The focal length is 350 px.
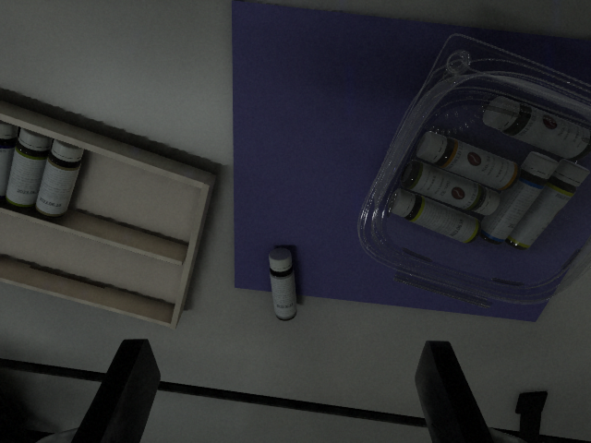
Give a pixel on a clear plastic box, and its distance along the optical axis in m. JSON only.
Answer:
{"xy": [456, 232], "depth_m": 0.251}

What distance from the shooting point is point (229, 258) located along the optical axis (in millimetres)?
357

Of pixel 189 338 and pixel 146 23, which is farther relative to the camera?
pixel 189 338

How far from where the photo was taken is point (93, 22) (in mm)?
255

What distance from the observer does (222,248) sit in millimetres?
351

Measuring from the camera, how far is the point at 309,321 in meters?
0.395

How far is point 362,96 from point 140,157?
183mm

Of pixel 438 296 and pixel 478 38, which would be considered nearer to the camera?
pixel 478 38

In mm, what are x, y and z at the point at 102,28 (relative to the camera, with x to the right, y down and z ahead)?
(-142, -142, 257)

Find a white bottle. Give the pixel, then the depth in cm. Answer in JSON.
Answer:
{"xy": [53, 197], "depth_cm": 30.1}

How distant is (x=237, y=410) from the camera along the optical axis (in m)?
0.487

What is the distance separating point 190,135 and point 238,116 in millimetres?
46

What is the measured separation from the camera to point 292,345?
0.416 meters

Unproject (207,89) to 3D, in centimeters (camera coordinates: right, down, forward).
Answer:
(-6.9, -10.3, 27.5)

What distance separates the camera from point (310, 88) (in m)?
0.267

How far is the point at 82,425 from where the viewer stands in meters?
0.085

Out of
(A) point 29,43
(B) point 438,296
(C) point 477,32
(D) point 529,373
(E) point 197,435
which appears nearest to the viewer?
(C) point 477,32

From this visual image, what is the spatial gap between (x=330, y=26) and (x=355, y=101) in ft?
0.180

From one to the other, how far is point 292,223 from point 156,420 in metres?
0.394
